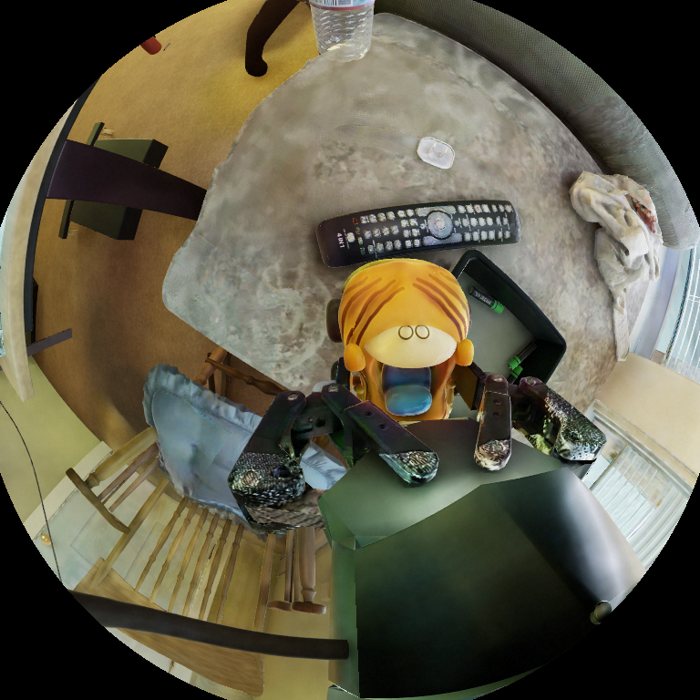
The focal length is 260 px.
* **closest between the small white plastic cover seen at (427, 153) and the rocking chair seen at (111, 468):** the small white plastic cover
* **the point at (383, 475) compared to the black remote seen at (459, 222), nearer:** the point at (383, 475)
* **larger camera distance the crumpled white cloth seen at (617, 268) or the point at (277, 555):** the point at (277, 555)
